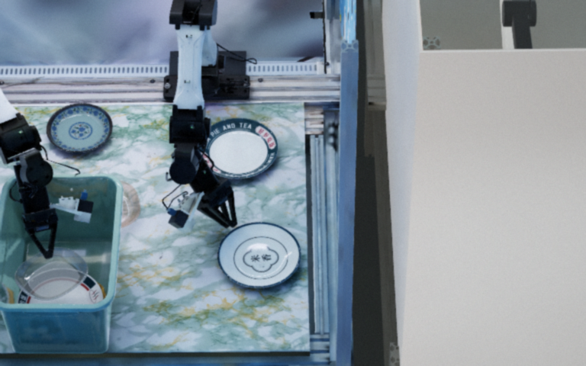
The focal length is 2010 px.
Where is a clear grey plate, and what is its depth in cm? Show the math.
Location: (45, 280)
Opposite edges: (24, 292), (79, 255)
Span in pixels = sqrt((79 - 24)^2 + (292 - 255)^2) = 66 px
Actual span ≈ 13.9 cm
Distance from the camera = focal length * actual span / span in pixels = 2010 * 13.9 / 66 = 423.3 cm
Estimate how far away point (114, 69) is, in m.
4.717
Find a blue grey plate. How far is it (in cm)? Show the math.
Location: (78, 118)
Opposite edges: (46, 127), (112, 127)
Span in pixels = 112 - 46 = 66 px
Actual span ≈ 15.1 cm
Distance from the camera = focal length * actual span / span in pixels = 2010 * 15.1 / 66 = 459.9 cm
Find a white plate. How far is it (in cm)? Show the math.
Location: (242, 253)
Opposite edges: (217, 255), (301, 255)
Span in pixels = 301 - 217 = 84 px
Actual span ≈ 18.1 cm
Distance from the camera = focal length * actual span / span in pixels = 2010 * 18.1 / 84 = 433.1 cm
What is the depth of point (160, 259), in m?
4.349
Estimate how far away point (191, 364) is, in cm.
419.2
